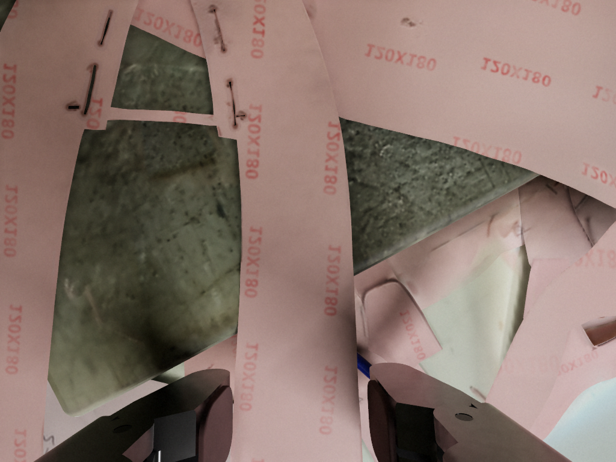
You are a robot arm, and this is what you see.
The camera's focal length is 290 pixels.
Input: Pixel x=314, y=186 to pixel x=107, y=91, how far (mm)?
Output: roughly 102 mm
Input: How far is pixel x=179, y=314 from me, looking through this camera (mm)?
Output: I'd say 137 mm.
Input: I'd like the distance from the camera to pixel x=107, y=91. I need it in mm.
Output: That's 132 mm.
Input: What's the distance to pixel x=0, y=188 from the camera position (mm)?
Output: That's 134 mm.
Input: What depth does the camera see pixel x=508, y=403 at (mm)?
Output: 138 mm or so.
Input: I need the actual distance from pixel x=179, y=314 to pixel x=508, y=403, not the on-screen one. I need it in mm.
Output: It comes to 161 mm.
